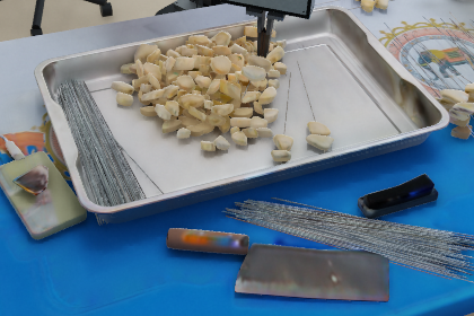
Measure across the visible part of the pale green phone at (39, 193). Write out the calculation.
Actual span ~ 8.4 cm
Endpoints: (14, 209), (64, 179)
Span in the image = sqrt((64 - 14)**2 + (209 - 179)**2) = 58 px
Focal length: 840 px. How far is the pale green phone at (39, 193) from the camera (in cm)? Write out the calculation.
Depth = focal length * actual span / span in the image = 840 * 8.4 / 58 = 121.7 cm
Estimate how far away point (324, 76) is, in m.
1.490
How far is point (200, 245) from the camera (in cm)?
113.5
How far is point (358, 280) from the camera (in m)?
1.119
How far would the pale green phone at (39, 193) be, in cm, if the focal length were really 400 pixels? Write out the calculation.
Depth = focal length * actual span / span in the image = 400 * 8.4 / 58 = 57.9 cm
